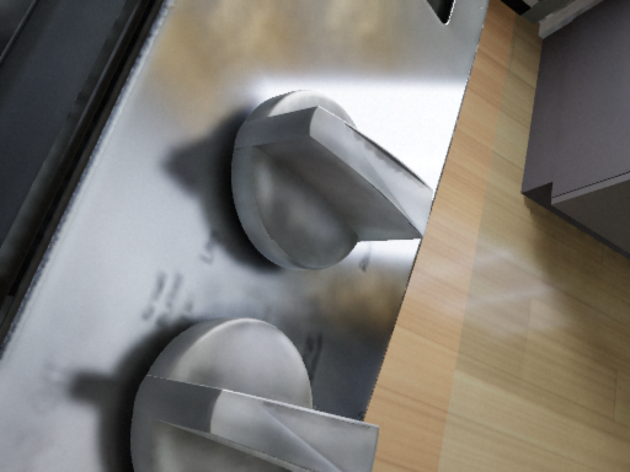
the depth at the range knob seen at (359, 193) (mm)? 158 mm
Is the spot at (556, 377) at a shallower depth than the spot at (257, 401)? Reply YES or NO. NO
The spot at (15, 226) vs the spot at (602, 143): is the first one nearer the camera? Reply YES or NO. YES
From the spot at (556, 377), how far is the range knob seen at (359, 193) (mm)? 1550 mm
Is the spot at (495, 267) less than 700 mm from the camera? Reply YES or NO. NO
Which one is closer up, the spot at (204, 1) or the spot at (212, 368)? the spot at (212, 368)
